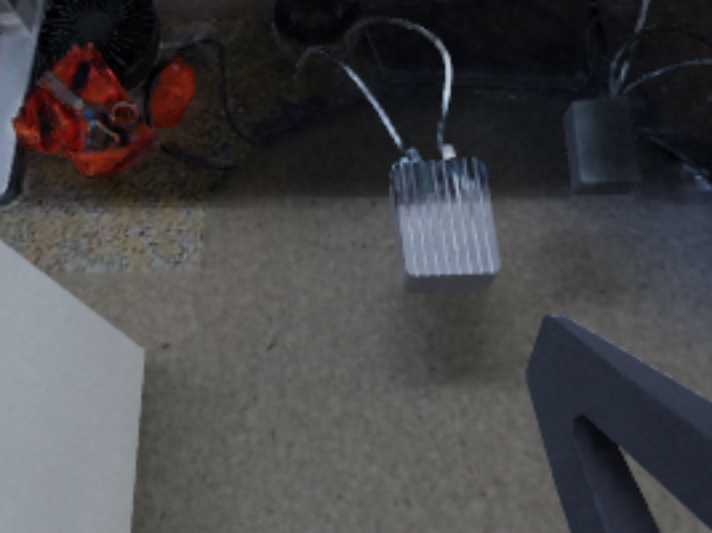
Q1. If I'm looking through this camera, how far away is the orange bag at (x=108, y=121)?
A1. 1004 mm

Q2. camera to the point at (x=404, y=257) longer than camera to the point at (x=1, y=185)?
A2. no

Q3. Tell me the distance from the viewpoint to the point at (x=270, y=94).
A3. 1083 mm

